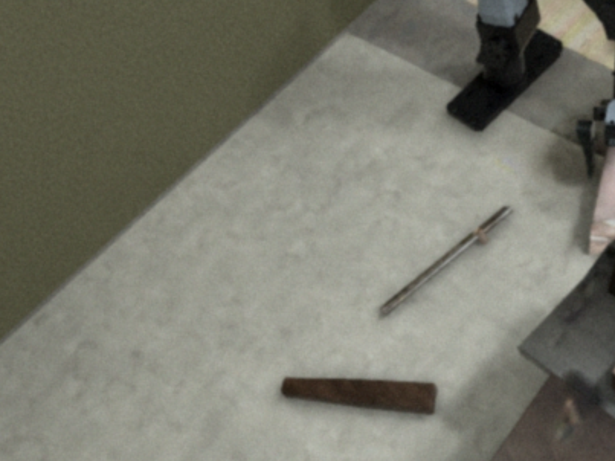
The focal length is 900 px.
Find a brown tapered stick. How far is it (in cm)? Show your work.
Position in the image: (365, 393)
Opposite edges: (282, 384), (436, 399)
Size in the image = sqrt((436 - 282)**2 + (399 - 384)**2) = 155 px
Actual size ~ 21.1 cm
Depth = focal length * actual size / size in the image = 900 * 21.1 / 155 = 122.5 cm
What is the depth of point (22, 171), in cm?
121.7
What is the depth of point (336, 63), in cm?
147.4
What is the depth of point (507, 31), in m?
1.231
